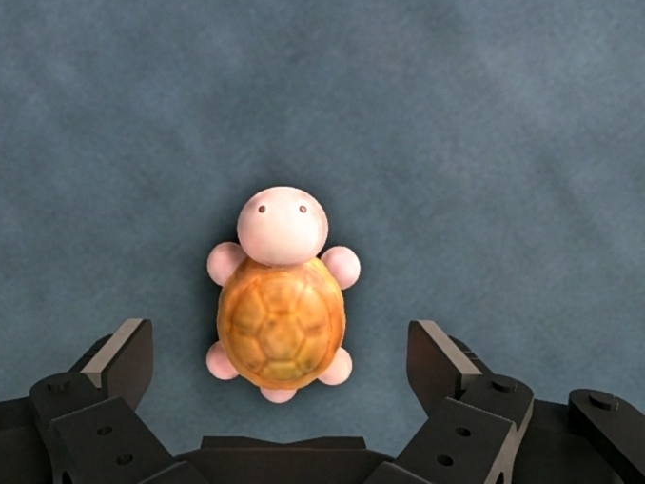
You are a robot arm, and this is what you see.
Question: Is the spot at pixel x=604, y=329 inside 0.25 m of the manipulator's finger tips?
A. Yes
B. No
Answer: A.

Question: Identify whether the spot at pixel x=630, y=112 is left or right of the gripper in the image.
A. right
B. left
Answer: A.

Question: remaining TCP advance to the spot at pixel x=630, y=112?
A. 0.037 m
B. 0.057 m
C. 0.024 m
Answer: C.

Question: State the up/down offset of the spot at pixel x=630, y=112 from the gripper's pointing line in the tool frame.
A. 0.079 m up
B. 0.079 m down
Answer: A.

